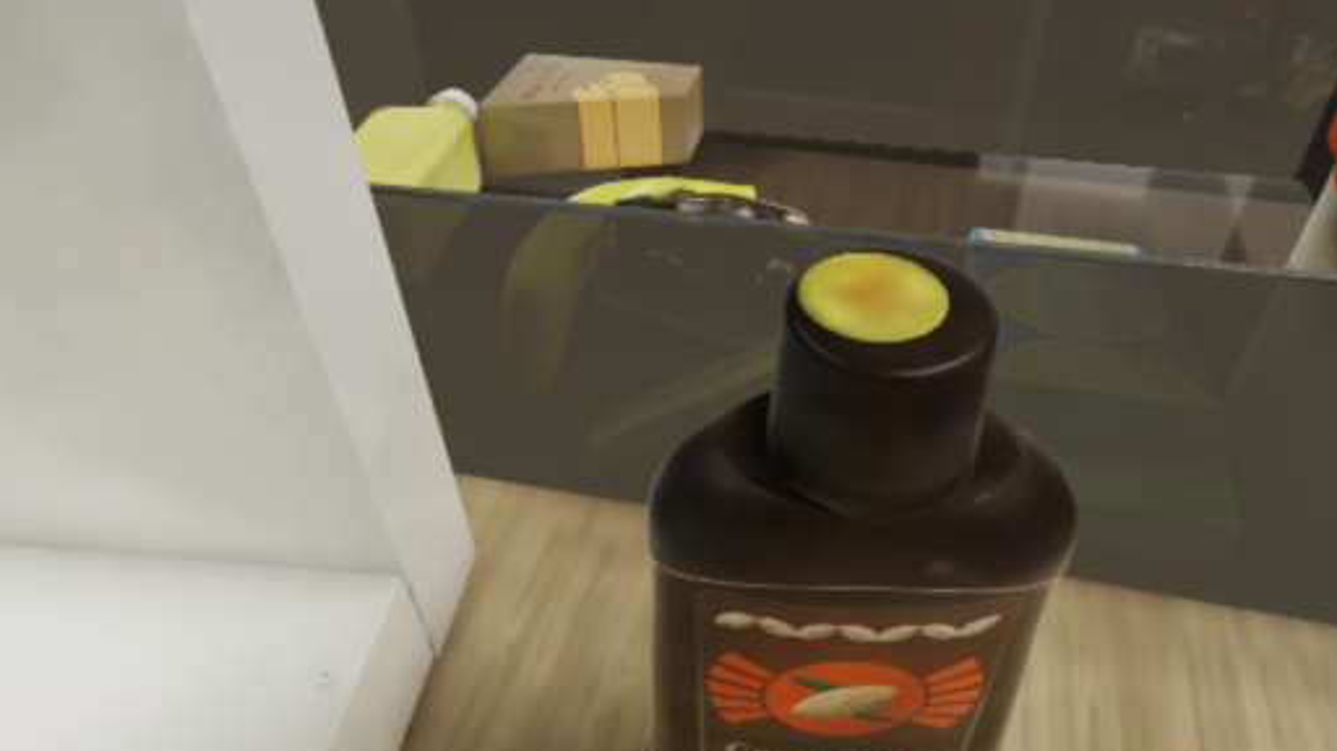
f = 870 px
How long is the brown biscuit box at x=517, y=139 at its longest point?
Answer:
about 117 millimeters
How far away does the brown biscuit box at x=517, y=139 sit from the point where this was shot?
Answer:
about 448 millimeters
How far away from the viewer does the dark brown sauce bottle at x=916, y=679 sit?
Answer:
about 154 millimeters
